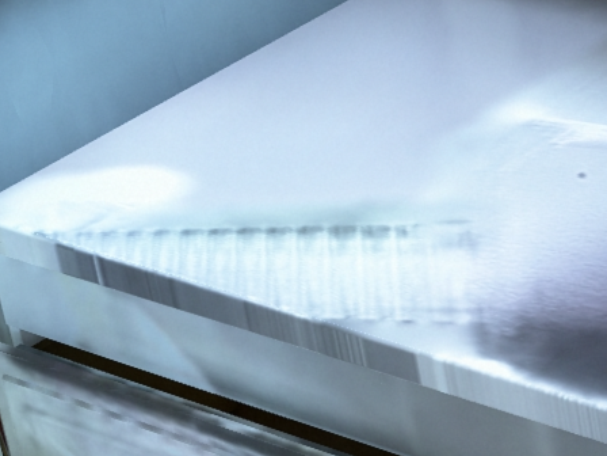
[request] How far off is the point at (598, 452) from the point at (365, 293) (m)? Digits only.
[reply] 0.19
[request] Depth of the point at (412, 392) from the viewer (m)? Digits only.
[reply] 2.04
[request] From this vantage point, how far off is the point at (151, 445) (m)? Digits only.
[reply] 2.21
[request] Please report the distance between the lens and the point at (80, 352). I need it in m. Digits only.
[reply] 2.35
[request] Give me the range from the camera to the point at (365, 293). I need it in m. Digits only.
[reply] 2.06
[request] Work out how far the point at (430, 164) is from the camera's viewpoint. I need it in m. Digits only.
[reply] 2.21
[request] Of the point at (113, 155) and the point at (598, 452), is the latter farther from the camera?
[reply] No.
